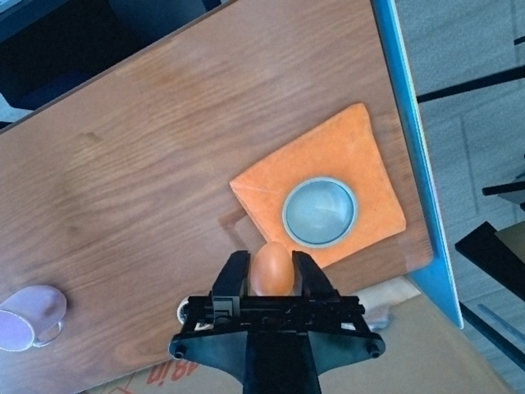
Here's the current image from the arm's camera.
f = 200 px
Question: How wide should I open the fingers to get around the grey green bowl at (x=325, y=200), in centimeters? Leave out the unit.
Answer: 7.1

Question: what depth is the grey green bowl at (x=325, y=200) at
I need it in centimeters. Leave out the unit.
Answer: 21.1

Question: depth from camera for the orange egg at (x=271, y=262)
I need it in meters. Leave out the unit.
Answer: 0.131

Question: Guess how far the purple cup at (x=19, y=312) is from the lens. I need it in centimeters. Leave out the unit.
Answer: 20.8

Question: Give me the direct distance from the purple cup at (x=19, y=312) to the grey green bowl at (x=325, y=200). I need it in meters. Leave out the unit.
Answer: 0.339

